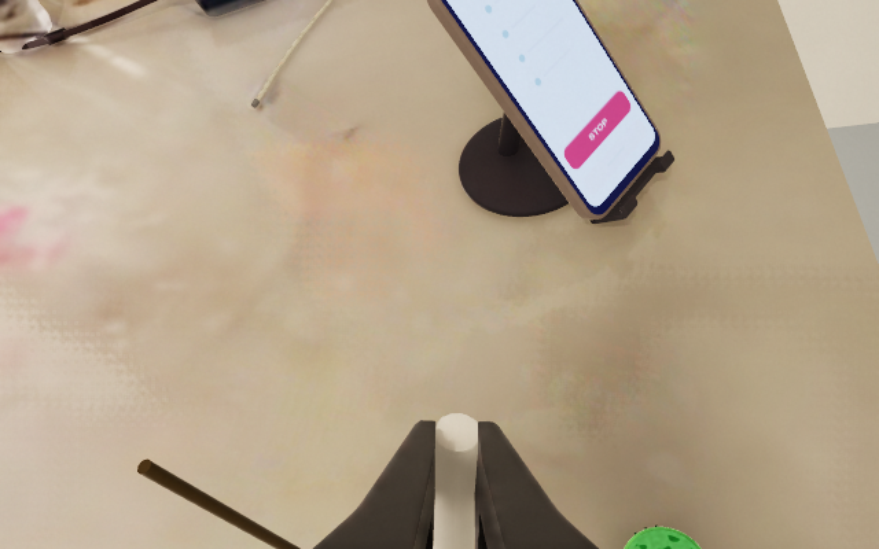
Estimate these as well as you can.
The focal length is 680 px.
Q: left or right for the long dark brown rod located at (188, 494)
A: left
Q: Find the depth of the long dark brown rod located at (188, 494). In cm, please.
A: 16.7 centimetres
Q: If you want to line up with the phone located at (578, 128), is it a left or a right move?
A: right
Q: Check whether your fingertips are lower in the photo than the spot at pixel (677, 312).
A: yes
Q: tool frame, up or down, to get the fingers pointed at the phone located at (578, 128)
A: down
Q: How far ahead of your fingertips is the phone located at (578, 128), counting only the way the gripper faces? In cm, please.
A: 30.3 centimetres
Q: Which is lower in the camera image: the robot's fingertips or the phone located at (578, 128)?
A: the robot's fingertips
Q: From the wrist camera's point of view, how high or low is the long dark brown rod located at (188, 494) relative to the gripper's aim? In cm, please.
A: down by 4.6 centimetres
